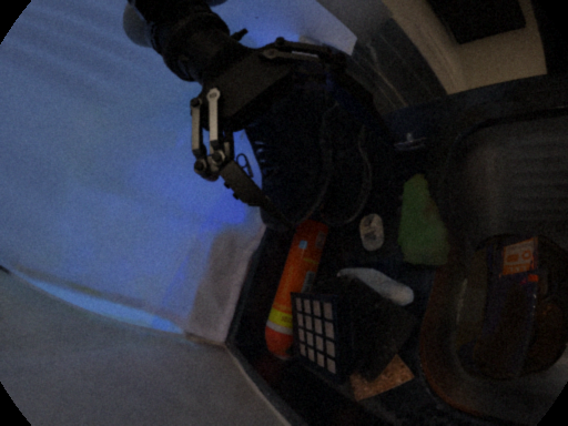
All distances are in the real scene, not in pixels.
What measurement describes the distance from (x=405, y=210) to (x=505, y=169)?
0.718ft

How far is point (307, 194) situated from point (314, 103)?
5.73 inches

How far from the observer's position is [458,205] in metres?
0.297

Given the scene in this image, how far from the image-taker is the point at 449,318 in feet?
0.940

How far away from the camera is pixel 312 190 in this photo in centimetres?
31.7

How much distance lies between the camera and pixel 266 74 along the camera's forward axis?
0.140 m

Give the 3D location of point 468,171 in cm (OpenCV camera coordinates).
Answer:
(31.0, -7.0, 28.9)

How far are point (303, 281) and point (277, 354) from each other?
0.139 metres

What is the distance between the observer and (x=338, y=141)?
349 millimetres

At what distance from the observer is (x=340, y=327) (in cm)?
23.2

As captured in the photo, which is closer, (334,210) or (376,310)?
(376,310)

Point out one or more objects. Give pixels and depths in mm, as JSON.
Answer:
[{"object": "brown translucent container", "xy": [504, 310], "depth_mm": 205}, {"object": "green crumpled sheet", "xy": [425, 231], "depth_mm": 236}, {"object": "orange aerosol can", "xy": [280, 325], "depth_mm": 340}, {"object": "black grid filter", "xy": [320, 347], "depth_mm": 267}]

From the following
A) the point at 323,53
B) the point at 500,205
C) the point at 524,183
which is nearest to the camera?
the point at 323,53

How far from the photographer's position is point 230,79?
14.2cm

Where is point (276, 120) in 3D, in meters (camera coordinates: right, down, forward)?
(-0.010, -0.125, 0.291)

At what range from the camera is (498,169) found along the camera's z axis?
0.837ft

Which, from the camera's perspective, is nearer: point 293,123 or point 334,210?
point 293,123

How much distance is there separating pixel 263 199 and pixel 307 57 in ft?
0.341
